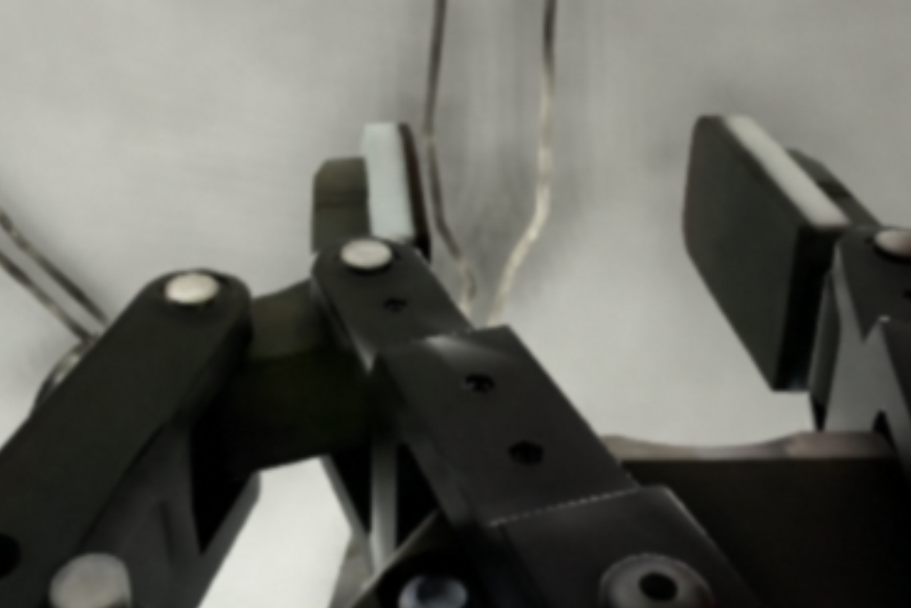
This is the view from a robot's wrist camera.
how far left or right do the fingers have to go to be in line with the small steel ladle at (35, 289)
left: 82 mm
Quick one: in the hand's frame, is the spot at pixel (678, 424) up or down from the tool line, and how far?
down: 68 mm
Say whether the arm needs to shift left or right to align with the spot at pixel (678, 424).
right
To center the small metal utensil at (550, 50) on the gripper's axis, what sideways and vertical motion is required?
right: 2 mm / up: 14 mm
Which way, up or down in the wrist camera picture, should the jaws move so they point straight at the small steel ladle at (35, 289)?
down
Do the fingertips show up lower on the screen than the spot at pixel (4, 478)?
no
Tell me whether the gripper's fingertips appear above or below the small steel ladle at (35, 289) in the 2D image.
above
